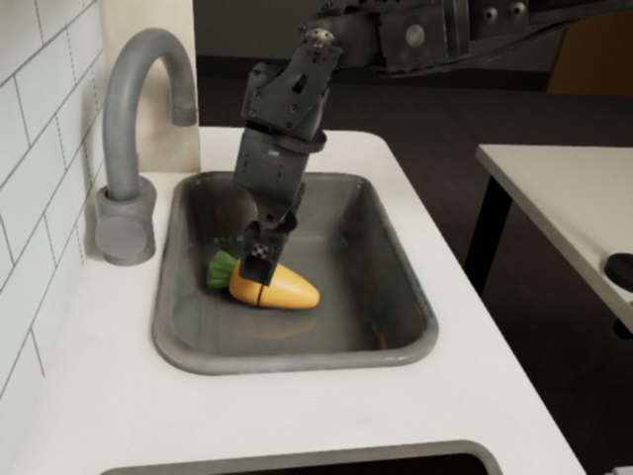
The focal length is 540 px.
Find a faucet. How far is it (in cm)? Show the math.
Position in the image: (124, 243)
Edges: (97, 225), (153, 224)
Span in the image = √((153 - 97)² + (225 - 224)²) = 56 px
Physical span ≈ 3.8 cm
Depth = focal length · physical span / span in the image = 540 · 3.8 / 56 = 36.6 cm
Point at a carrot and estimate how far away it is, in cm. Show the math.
Position in the image: (284, 293)
Edges: (279, 308), (300, 277)
Span in the image = √((300 - 279)² + (308 - 277)²) = 37 px
Physical span ≈ 3.0 cm
Depth = focal length · physical span / span in the image = 540 · 3.0 / 37 = 43.8 cm
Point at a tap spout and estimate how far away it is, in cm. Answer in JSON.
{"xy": [117, 105], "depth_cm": 32.8}
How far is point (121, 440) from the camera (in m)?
0.26
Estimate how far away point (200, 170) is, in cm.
49.8
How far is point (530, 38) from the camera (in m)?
0.30
